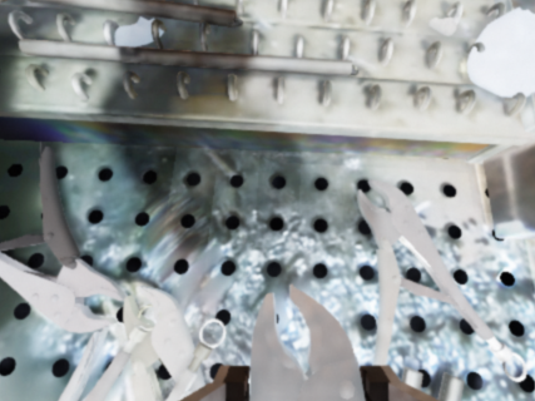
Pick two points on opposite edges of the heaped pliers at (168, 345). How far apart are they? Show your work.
Actual size ≈ 5.8 cm
Edges: (131, 351), (192, 342)
Apparent size = √((192 - 131)² + (351 - 342)²) = 62 px
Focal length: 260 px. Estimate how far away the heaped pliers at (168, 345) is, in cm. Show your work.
Depth = focal length × actual size / apparent size = 260 × 5.8 / 62 = 24.3 cm
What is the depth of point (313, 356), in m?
0.13
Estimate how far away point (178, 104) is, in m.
0.25
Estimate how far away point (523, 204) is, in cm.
26.2
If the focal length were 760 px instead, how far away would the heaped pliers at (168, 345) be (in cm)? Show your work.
Depth = focal length × actual size / apparent size = 760 × 5.8 / 62 = 71.1 cm
